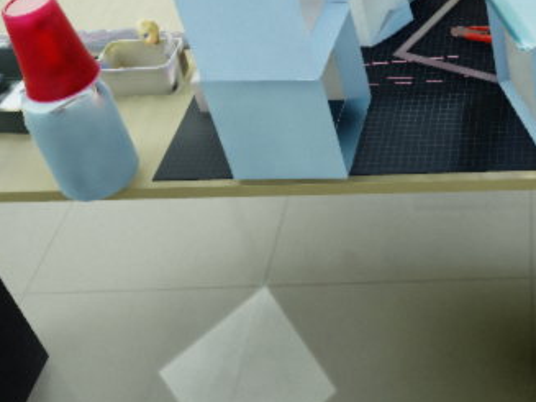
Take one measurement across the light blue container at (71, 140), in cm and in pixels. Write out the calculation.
Actual size ≈ 10.7 cm
Edge pixels: (41, 155), (122, 119)
Apparent size = √((122 - 41)² + (155 - 119)²) = 89 px
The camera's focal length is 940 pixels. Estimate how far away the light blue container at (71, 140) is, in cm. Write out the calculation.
Distance from the camera = focal length · actual size / apparent size = 940 · 10.7 / 89 = 113.0 cm
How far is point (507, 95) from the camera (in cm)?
122.3
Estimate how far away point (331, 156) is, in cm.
113.6
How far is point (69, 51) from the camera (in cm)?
112.7
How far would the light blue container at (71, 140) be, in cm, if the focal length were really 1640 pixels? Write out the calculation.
Distance from the camera = focal length · actual size / apparent size = 1640 · 10.7 / 89 = 197.2 cm
